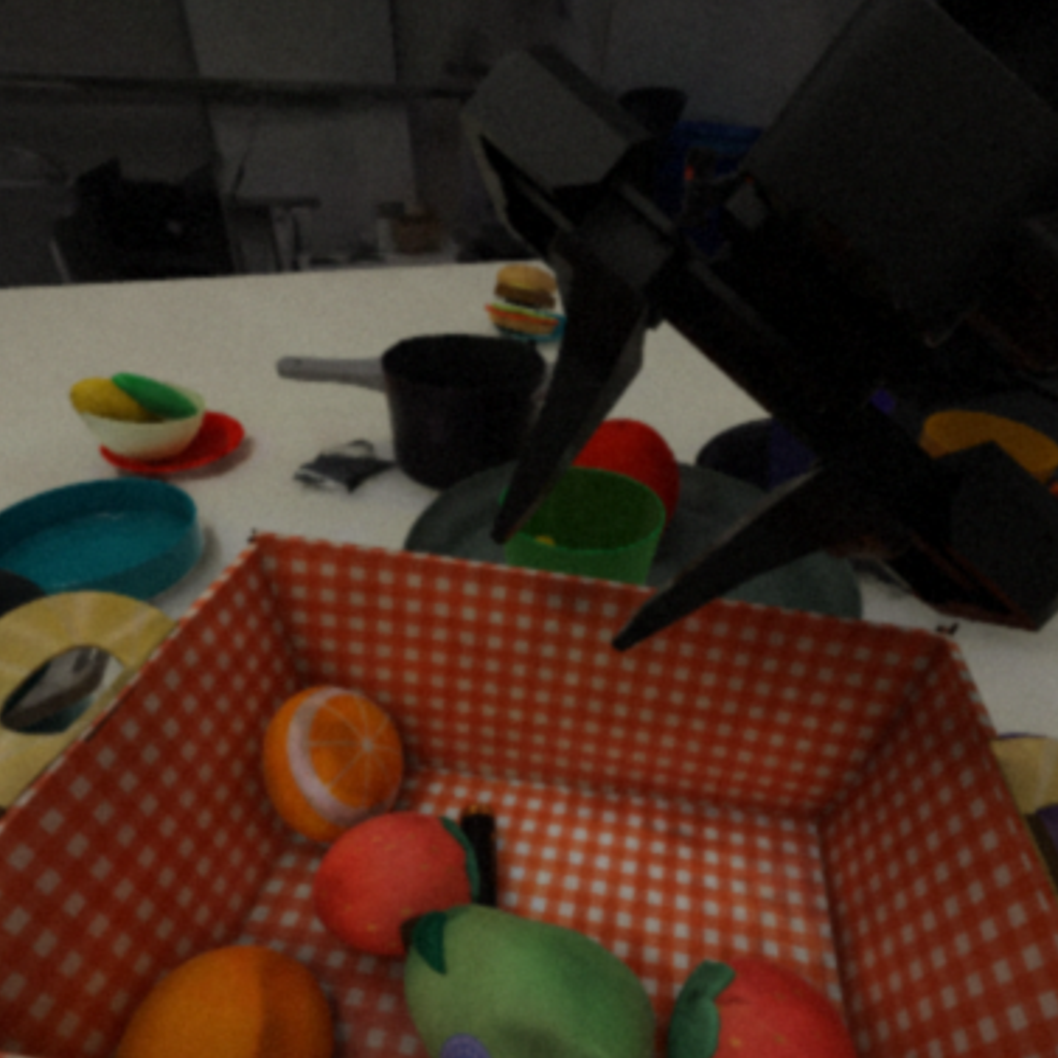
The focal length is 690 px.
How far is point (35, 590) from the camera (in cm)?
25.2
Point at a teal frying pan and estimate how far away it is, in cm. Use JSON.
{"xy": [122, 554], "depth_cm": 41.1}
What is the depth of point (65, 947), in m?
0.176
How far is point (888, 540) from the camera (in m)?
0.164
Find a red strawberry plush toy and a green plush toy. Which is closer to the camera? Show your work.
Red strawberry plush toy: pixel (380, 882), depth ~ 21.2 cm
Green plush toy: pixel (512, 1039), depth ~ 17.2 cm
Depths: 17.2 < 21.2
Closer: green plush toy
